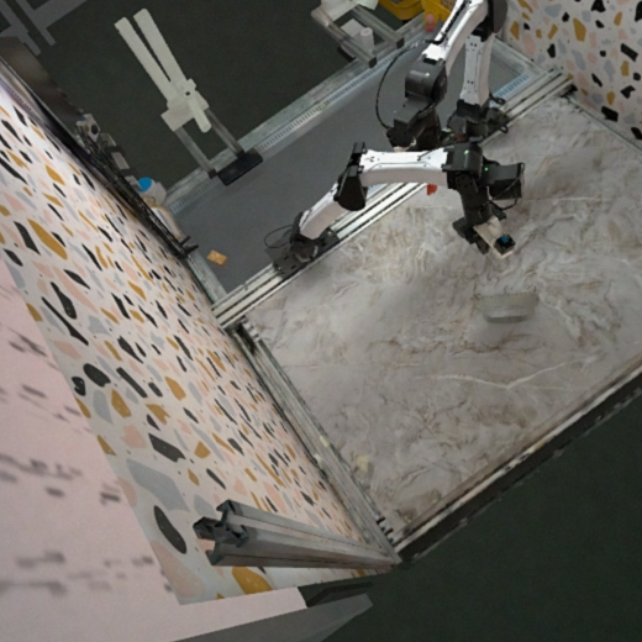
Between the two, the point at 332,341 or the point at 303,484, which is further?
the point at 332,341

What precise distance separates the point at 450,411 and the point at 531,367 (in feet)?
0.716

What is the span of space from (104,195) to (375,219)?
28.70 inches

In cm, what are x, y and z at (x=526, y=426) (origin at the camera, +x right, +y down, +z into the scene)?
(46.5, 24.0, 122.3)

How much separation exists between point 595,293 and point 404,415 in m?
0.550

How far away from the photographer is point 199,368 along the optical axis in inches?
37.28

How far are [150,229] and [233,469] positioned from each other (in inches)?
39.58

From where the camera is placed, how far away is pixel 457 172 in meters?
1.062

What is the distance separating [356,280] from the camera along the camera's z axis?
1478 millimetres

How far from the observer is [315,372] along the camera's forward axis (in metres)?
1.392

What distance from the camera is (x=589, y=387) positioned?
122.9 centimetres

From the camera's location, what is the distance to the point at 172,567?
0.353 meters

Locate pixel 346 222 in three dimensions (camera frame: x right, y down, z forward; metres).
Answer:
(0.073, -0.284, 1.566)

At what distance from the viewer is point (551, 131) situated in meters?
1.539

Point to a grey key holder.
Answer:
[485, 301]

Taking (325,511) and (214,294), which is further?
(214,294)

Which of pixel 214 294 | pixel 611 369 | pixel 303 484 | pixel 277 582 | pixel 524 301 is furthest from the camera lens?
pixel 214 294

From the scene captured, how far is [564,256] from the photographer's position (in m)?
1.374
